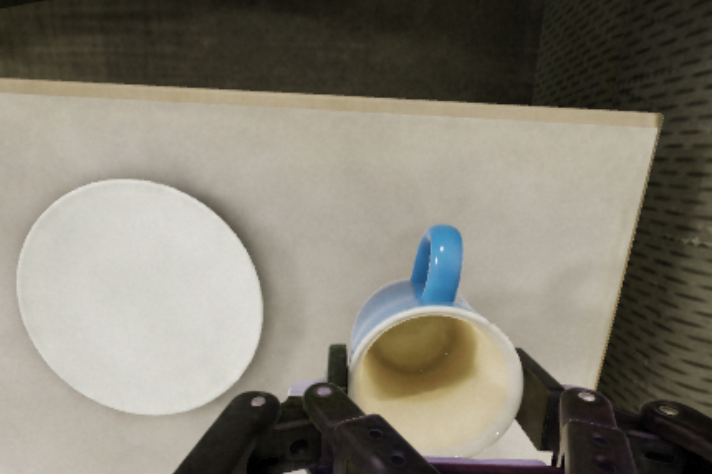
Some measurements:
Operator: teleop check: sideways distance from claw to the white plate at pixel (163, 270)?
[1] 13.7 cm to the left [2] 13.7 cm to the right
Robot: 1
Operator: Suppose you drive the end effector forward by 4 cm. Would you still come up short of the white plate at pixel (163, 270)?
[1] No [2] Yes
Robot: 2
